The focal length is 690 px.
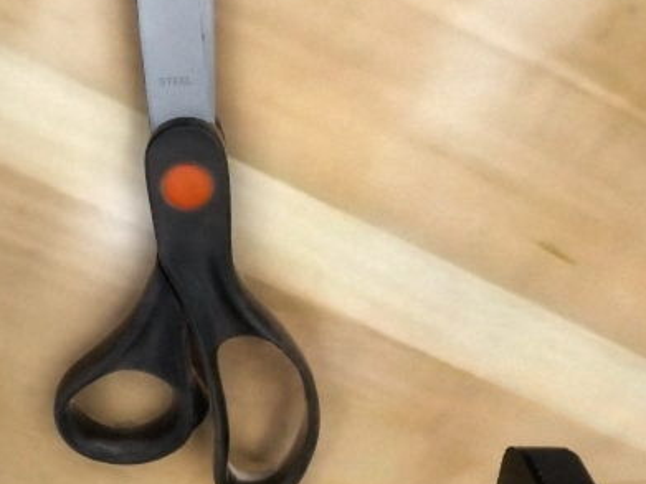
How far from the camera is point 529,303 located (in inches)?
7.46

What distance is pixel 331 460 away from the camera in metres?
0.21

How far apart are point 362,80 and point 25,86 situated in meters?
0.07

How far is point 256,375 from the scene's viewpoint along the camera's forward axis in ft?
0.62

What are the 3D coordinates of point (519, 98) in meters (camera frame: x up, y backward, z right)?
(0.032, -0.161, 0.043)

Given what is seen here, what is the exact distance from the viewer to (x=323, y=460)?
0.21m

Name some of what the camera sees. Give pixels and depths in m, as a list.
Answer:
- black scissors (149,336): 0.167 m

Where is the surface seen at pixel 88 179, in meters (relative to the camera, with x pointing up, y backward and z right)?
(0.015, -0.156, -0.056)

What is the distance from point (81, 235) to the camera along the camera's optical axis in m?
0.16

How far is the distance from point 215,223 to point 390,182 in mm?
44

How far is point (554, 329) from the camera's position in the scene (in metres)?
0.20

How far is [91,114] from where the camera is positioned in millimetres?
148

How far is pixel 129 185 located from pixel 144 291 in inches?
1.02

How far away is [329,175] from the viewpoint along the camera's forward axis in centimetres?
16.4
